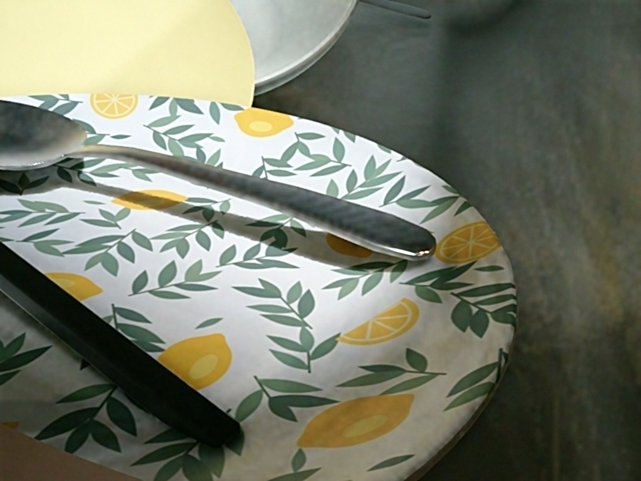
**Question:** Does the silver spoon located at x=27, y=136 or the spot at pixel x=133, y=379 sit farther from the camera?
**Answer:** My answer is the silver spoon located at x=27, y=136.

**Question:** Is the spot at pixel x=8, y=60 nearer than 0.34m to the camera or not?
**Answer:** yes

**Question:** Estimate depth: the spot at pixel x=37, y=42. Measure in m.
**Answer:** Depth: 0.262m.

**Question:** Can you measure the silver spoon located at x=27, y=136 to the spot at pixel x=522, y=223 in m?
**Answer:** It comes to 0.160m.

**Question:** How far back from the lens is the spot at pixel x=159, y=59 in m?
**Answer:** About 0.274m.

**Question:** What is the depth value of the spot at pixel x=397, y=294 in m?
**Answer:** That's 0.160m.

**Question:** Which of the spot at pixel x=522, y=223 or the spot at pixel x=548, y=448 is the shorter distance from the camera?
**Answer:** Going with the spot at pixel x=548, y=448.

